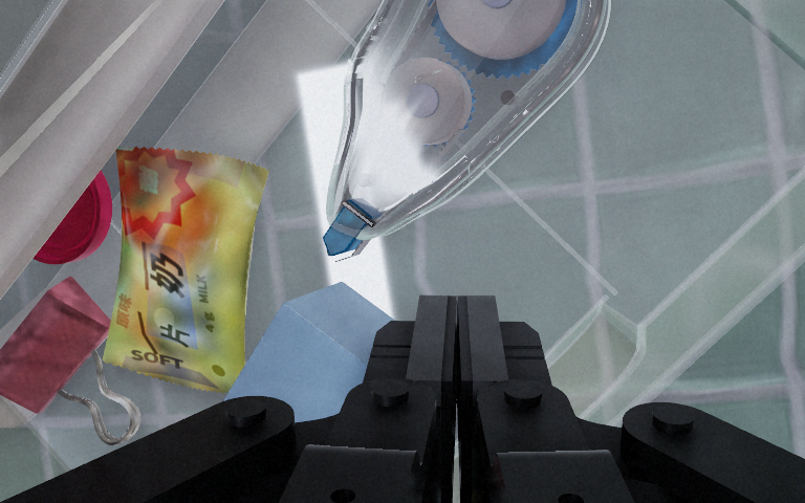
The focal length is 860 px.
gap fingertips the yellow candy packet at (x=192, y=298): 7.6 cm
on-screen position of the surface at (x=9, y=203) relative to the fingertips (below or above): above
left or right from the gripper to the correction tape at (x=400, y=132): left
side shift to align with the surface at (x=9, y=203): left: 8.1 cm
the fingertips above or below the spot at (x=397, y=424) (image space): above
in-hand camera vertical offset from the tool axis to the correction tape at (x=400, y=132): up: 3.3 cm
